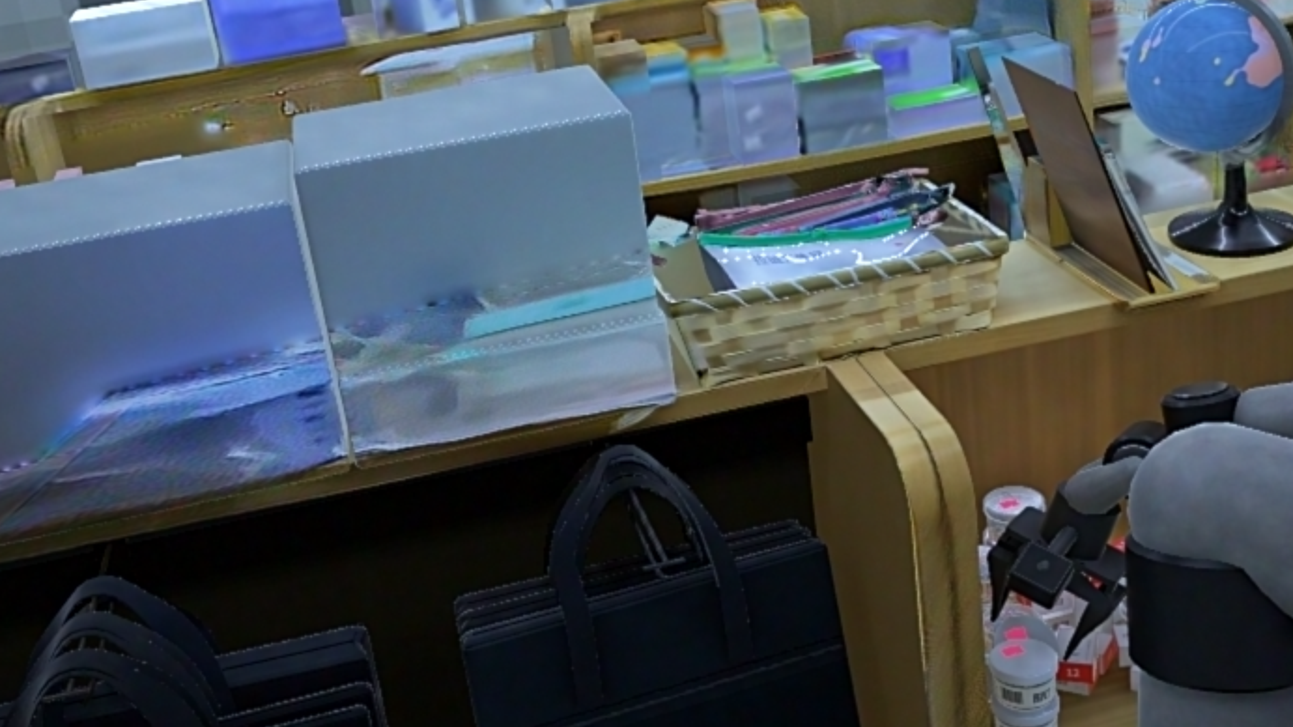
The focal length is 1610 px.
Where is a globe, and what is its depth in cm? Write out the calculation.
Pixel: (1193, 55)
Endpoints: (1141, 122), (1290, 118)
Span in the image = √((1290 - 1141)² + (122 - 118)²) = 149 px
Physical span ≈ 13.0 cm
Distance from the camera = focal length · physical span / span in the image = 1610 · 13.0 / 149 = 140.5 cm
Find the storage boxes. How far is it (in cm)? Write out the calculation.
Pixel: (227, 361)
Endpoints: (250, 145), (321, 478)
Span in the image = √((321 - 250)² + (478 - 145)²) = 340 px
Physical span ≈ 29.3 cm
Distance from the camera = focal length · physical span / span in the image = 1610 · 29.3 / 340 = 138.7 cm
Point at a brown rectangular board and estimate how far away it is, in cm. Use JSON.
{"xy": [1097, 247], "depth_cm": 151.2}
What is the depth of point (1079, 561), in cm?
136.5
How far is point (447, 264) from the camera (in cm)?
129.3
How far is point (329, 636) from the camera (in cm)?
140.3
